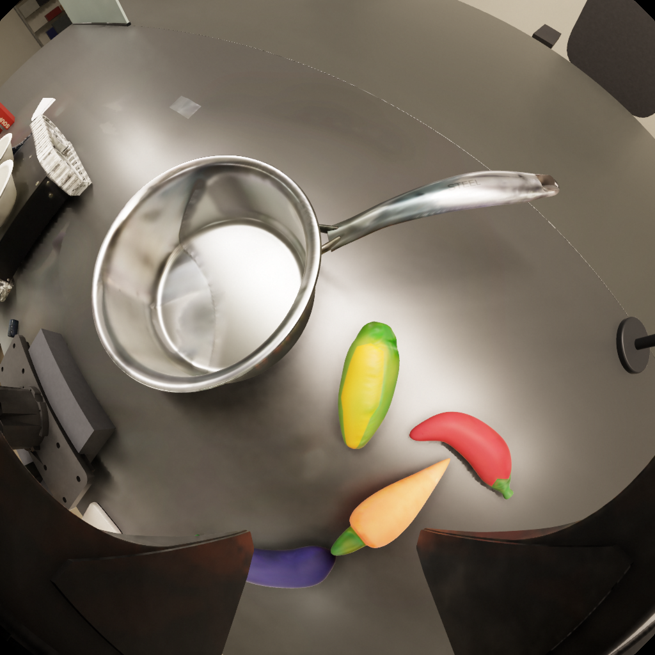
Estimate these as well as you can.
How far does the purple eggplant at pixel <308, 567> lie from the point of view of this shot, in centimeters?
approx. 19.1 cm
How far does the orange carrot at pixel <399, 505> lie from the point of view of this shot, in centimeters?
approx. 19.9 cm
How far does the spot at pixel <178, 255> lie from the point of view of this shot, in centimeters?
approx. 28.0 cm
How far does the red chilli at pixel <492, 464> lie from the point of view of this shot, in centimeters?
approx. 20.6 cm
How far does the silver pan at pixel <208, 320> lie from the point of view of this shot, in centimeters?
approx. 26.5 cm
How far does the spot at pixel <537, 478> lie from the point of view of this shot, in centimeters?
approx. 22.7 cm
